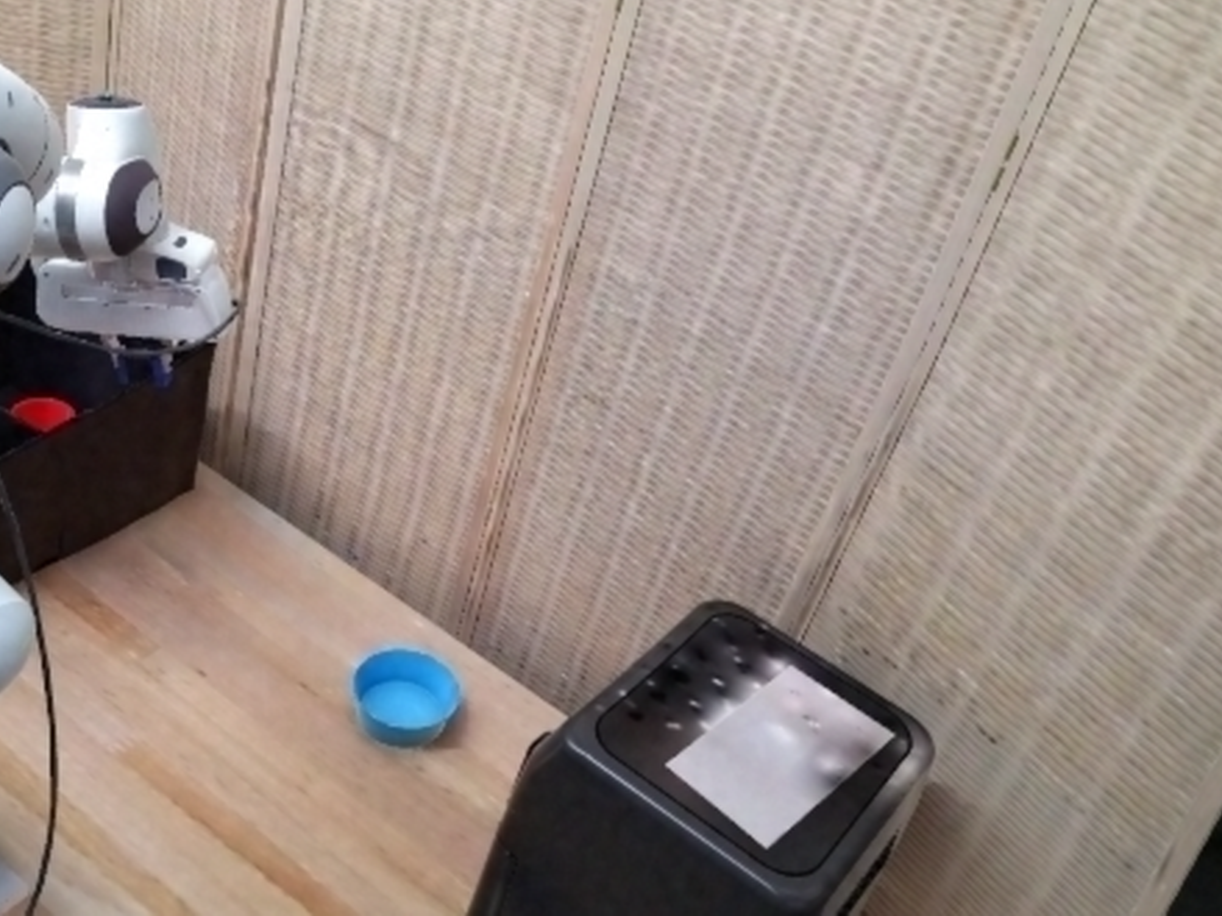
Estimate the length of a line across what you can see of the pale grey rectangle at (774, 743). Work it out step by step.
Actual size ≈ 11.1 cm
Edges: (740, 705), (823, 798)
Size in the image = √((823 - 740)² + (798 - 705)²) = 125 px
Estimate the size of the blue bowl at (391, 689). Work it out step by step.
Actual size ≈ 11.6 cm
Edges: (356, 698), (459, 698)
Size in the image = 459 - 356 = 103 px
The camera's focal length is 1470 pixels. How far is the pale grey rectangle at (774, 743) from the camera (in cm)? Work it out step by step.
Distance from the camera = focal length × actual size / size in the image = 1470 × 11.1 / 125 = 130.5 cm
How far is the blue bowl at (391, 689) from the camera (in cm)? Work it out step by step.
Distance from the camera = focal length × actual size / size in the image = 1470 × 11.6 / 103 = 165.6 cm
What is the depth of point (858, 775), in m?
1.267
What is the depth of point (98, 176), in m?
1.348
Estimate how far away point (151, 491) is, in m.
1.788
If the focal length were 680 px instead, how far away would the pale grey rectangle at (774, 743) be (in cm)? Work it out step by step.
Distance from the camera = focal length × actual size / size in the image = 680 × 11.1 / 125 = 60.4 cm
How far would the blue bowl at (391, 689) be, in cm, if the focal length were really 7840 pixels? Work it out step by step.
Distance from the camera = focal length × actual size / size in the image = 7840 × 11.6 / 103 = 883.0 cm
